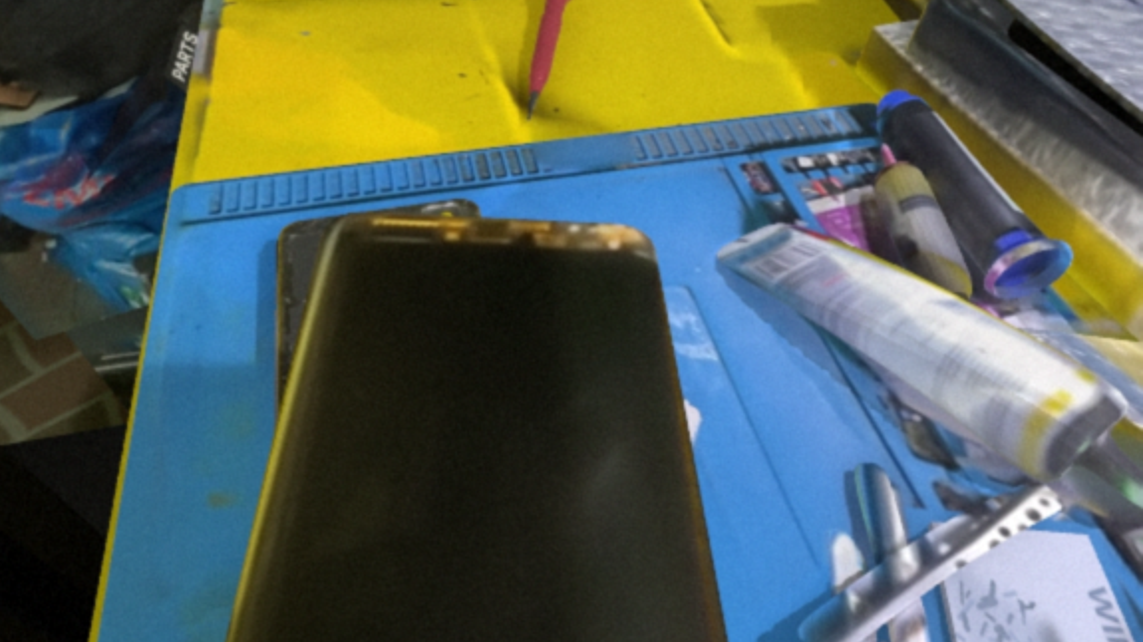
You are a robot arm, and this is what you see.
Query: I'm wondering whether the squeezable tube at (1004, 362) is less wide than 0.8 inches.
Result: no
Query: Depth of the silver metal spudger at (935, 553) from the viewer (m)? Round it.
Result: 0.19 metres
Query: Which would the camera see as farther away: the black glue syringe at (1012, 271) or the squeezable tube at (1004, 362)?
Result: the black glue syringe
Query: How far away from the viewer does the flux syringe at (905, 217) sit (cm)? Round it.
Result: 25 centimetres
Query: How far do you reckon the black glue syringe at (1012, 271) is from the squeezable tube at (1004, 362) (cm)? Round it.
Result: 6 centimetres
